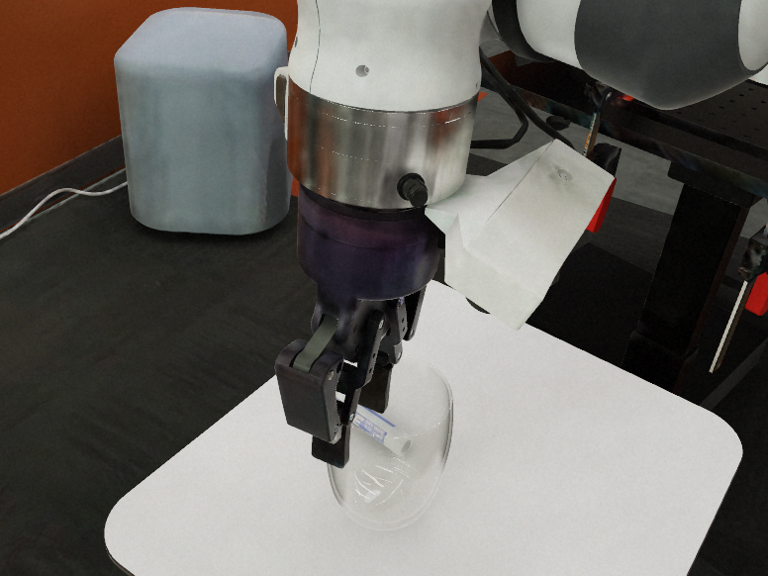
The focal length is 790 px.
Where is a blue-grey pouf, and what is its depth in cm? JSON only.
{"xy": [221, 117], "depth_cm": 177.2}
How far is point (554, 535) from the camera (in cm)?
57.7
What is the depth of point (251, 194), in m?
1.893
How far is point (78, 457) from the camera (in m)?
1.423
